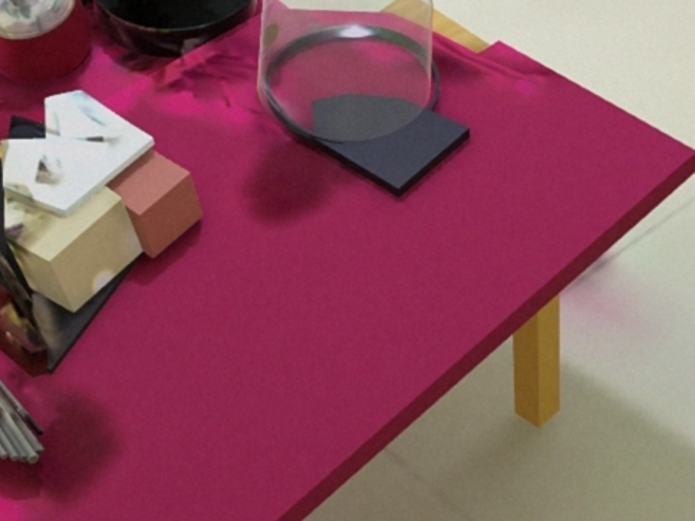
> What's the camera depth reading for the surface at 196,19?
7.7 feet.
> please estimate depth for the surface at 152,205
6.7 feet.
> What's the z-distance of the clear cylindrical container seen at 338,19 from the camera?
6.9 feet.
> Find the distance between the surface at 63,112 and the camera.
6.9 feet.
